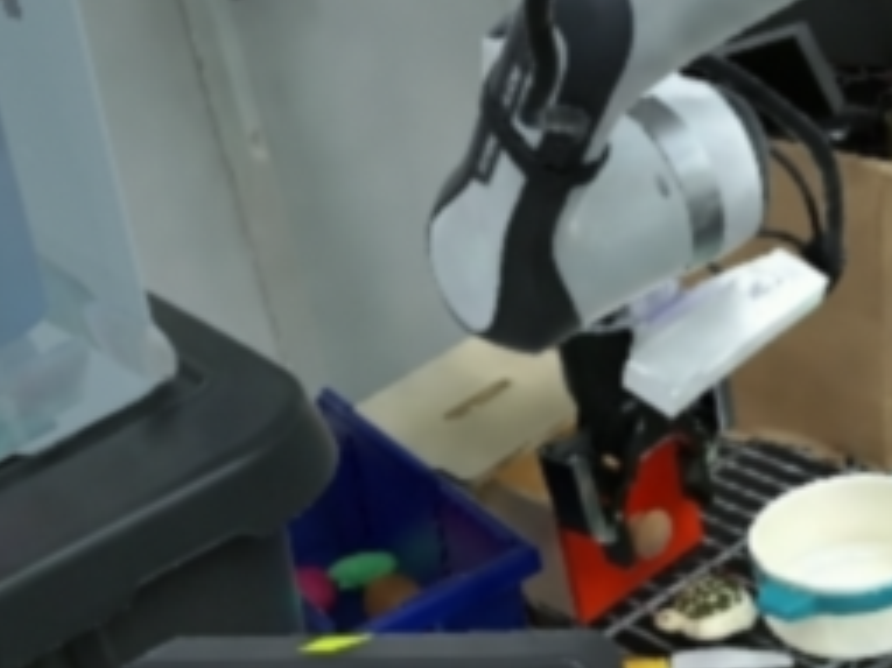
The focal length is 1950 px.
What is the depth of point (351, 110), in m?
2.153
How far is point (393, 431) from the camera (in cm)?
132.9
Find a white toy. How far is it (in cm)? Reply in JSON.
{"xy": [701, 617], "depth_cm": 122.7}
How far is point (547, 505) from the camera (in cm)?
123.5
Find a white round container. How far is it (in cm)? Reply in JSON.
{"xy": [823, 550], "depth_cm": 128.0}
